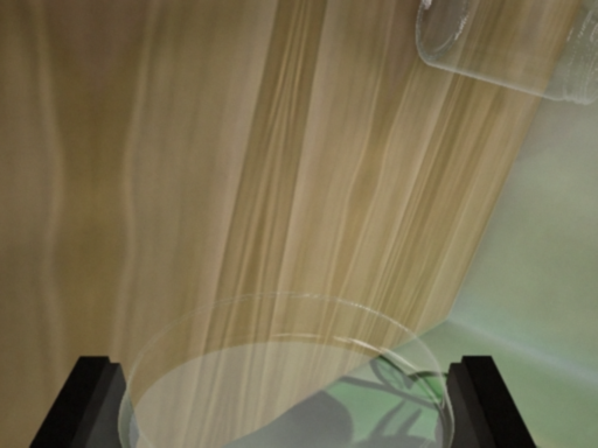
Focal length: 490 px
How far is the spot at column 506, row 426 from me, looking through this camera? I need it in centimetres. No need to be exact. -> 10
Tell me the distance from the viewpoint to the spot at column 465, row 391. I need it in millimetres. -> 105
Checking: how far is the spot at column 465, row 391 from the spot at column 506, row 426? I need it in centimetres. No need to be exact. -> 1
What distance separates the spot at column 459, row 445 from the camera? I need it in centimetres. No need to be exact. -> 11
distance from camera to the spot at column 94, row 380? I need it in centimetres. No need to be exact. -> 11
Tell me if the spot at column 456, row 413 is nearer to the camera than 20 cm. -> yes
